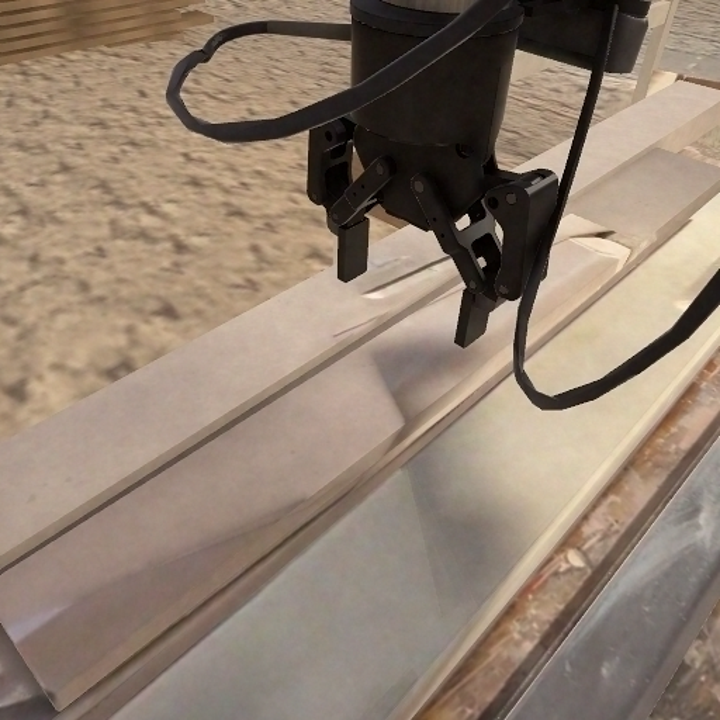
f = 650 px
Operator: distance camera the board at [255, 502]
Robot: 34.5cm
Operator: I'd like the distance from the camera to the spot at pixel [684, 345].
Robot: 46.2cm
Operator: From the camera, how far is the spot at pixel [641, 432]?
Robot: 43.7cm
Operator: If I'm looking through this camera, how far away is the spot at pixel [10, 485]?
Robot: 35.9cm
Operator: Tell me how far it is between the spot at pixel [519, 65] and the board at [255, 502].
Robot: 204.4cm
Operator: How far apart, point to point, are the spot at pixel [641, 432] and the spot at pixel [152, 418]?
Robot: 31.8cm
